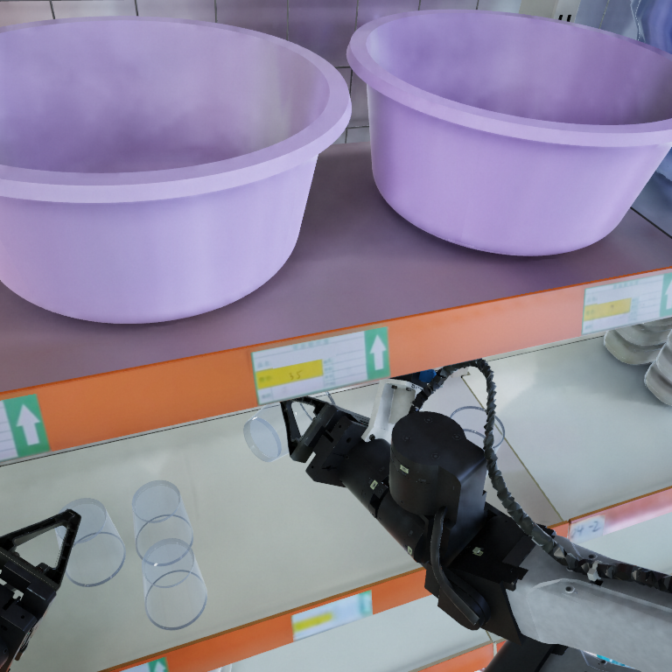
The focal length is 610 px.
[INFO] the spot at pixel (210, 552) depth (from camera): 28.4 inches.
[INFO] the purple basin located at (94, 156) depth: 21.2 inches.
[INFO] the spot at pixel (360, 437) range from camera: 21.8 inches.
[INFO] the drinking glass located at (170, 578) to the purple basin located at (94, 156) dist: 16.3 inches.
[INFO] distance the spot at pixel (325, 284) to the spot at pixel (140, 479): 18.4 inches.
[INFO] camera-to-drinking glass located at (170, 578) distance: 24.2 inches.
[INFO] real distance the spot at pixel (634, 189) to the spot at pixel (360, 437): 12.0 inches.
